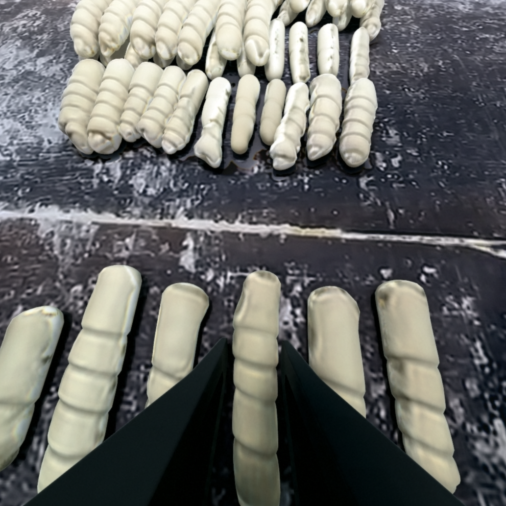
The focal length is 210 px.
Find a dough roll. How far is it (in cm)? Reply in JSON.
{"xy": [254, 366], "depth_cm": 9.3}
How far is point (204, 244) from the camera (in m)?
0.134
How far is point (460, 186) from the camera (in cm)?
14.8
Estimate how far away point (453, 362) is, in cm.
10.8
